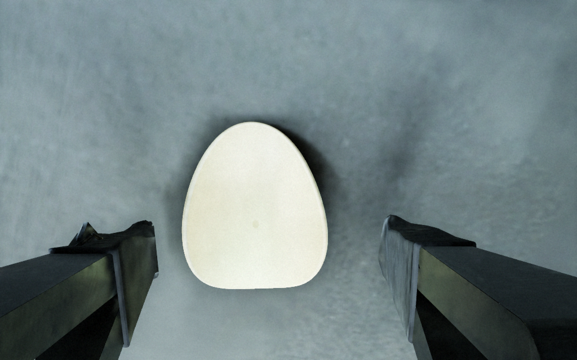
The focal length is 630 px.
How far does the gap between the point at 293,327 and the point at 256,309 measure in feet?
0.042

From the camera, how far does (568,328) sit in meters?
0.080

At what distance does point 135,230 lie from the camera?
0.487 feet

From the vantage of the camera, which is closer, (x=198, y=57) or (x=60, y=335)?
(x=60, y=335)

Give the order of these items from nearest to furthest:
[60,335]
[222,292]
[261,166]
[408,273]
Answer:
[60,335] → [408,273] → [261,166] → [222,292]

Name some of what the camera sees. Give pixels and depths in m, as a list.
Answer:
- chip (225, 233): 0.158 m

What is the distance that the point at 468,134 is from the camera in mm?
156

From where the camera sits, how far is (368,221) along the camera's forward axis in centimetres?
16.8

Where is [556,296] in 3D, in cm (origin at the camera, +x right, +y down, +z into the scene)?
(3.9, 1.7, 9.1)

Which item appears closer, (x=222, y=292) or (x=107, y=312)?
(x=107, y=312)

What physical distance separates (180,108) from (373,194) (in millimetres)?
53

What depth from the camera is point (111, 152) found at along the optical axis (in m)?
0.156

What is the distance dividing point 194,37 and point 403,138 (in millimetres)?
56

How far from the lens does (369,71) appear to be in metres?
0.147

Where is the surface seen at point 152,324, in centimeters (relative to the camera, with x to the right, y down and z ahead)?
(-3.9, 4.2, 18.4)

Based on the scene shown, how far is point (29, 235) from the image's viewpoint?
16.8 centimetres

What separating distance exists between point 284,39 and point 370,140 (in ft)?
0.109

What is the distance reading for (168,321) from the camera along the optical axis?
184 millimetres
